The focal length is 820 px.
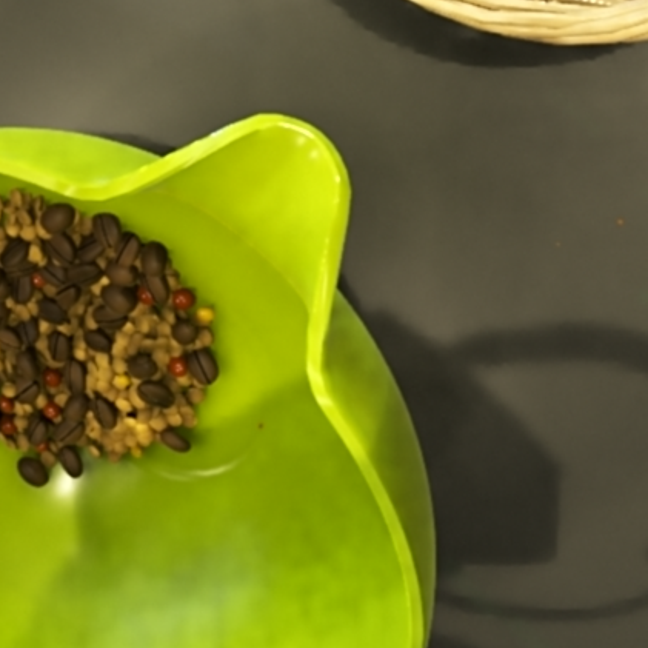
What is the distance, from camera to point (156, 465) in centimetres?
27.0

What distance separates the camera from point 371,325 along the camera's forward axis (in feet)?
0.77

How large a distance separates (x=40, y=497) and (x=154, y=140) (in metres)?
0.13

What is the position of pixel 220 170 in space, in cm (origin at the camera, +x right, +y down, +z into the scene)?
(-1.7, -2.5, 13.3)

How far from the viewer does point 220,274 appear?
0.743 feet

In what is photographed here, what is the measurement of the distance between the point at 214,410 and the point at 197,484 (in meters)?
0.03

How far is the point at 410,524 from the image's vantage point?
0.14 meters

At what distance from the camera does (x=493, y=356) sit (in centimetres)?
22.9

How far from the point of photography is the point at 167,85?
0.726 ft

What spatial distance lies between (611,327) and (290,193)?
123 mm

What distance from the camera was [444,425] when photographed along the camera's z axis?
24.2cm

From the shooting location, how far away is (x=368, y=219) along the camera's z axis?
0.22m

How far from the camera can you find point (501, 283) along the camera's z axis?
8.67 inches

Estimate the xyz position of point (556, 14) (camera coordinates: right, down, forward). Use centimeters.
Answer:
(4.1, -5.5, 13.3)

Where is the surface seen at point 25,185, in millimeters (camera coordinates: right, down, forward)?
(-79, -34, 204)

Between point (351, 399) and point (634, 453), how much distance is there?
0.13 m
